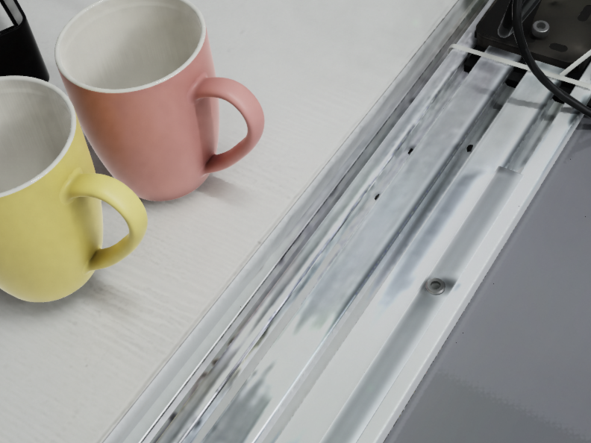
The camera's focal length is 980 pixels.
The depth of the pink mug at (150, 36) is fifty-six centimetres.
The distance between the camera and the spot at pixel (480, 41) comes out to sixty-two centimetres.
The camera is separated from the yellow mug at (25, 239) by forty-six centimetres.
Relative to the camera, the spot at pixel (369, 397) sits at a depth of forty-seven centimetres.
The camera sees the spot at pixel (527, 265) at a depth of fifty-three centimetres.
